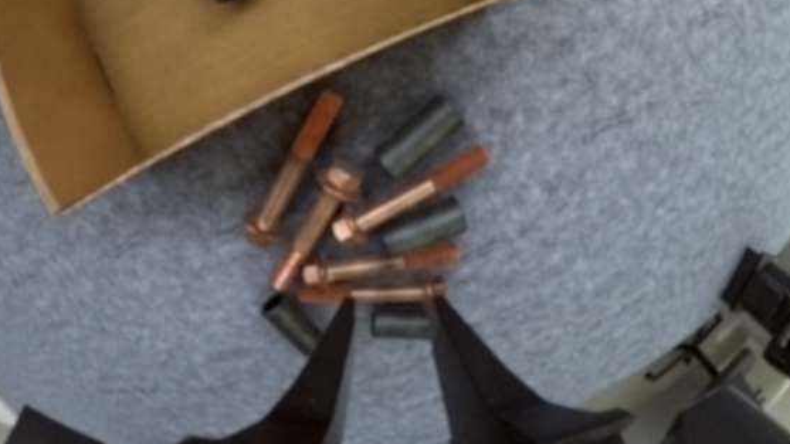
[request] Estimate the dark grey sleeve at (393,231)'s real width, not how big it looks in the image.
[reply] 0.018 meters
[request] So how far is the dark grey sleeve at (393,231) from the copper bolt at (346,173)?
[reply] 0.033 meters
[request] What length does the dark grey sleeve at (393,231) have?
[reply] 0.035 meters
